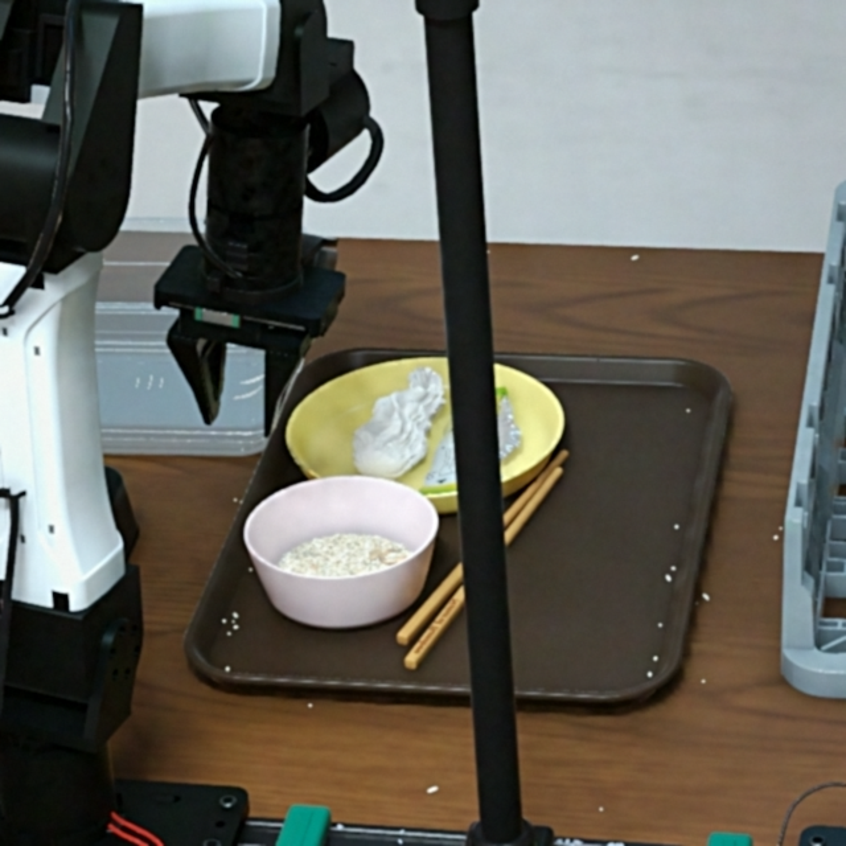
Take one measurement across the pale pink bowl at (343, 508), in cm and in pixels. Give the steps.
Actual size ≈ 11.0 cm
Edge pixels: (250, 552), (432, 552)
Size in pixels = 432 − 250 = 182 px
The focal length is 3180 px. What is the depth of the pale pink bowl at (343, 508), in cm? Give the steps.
Depth = focal length × actual size ÷ size in pixels = 3180 × 11.0 ÷ 182 = 192.2 cm
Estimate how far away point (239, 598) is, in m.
1.98
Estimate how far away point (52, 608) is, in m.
1.67
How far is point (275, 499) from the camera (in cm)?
198.6
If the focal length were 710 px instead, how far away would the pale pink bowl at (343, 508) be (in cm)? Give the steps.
Depth = focal length × actual size ÷ size in pixels = 710 × 11.0 ÷ 182 = 42.9 cm
